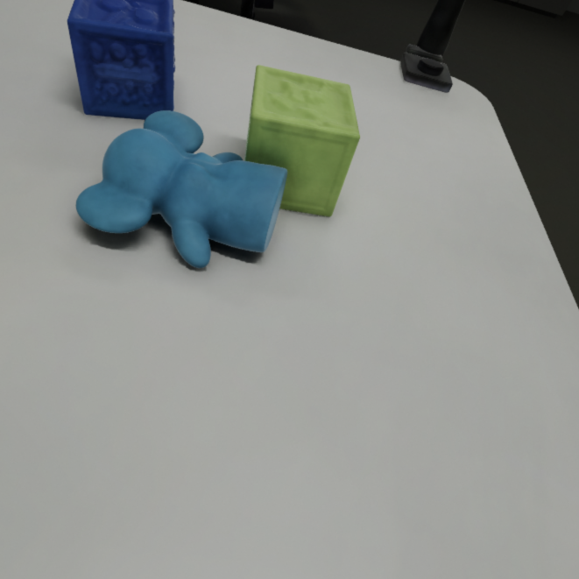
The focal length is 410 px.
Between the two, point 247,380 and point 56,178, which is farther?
point 56,178

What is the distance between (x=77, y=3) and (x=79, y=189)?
10.6 centimetres

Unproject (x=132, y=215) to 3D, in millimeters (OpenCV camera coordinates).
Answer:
(-70, -33, 185)

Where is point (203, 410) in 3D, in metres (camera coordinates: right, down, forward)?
(-0.033, 0.046, 0.158)

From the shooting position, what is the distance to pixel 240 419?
6.27 inches

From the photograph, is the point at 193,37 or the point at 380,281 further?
the point at 193,37

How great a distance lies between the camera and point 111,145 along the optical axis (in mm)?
189

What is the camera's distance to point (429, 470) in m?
0.162

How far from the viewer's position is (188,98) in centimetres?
29.0

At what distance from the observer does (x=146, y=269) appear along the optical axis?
7.58 inches

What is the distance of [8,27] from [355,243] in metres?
0.299

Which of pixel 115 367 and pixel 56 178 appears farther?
pixel 56 178

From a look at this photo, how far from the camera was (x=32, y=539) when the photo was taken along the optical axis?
124 millimetres

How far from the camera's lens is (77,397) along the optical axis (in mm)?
152

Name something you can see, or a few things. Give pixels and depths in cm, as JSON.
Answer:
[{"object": "royal blue block", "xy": [144, 67], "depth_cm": 23.8}, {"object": "light green block", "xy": [287, 117], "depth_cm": 19.5}, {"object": "blue toy", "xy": [172, 169], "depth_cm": 19.1}]

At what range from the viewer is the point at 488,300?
0.747 ft

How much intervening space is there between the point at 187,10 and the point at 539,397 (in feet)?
1.378

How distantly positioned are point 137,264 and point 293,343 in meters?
0.082
